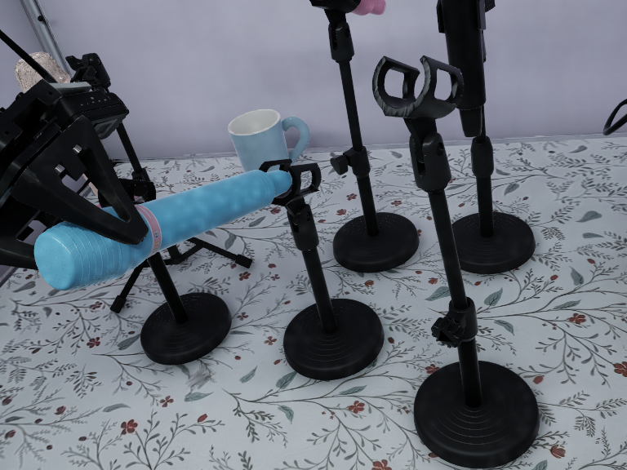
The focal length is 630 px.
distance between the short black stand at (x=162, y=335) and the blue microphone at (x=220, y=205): 34.3 cm
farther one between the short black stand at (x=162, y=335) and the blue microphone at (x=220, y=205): the short black stand
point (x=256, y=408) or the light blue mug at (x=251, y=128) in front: point (x=256, y=408)
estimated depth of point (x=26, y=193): 33.4 cm
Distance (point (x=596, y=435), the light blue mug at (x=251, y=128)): 67.1 cm
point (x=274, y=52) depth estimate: 101.8 cm
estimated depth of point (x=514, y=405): 56.8 cm
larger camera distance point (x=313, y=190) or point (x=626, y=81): point (x=626, y=81)
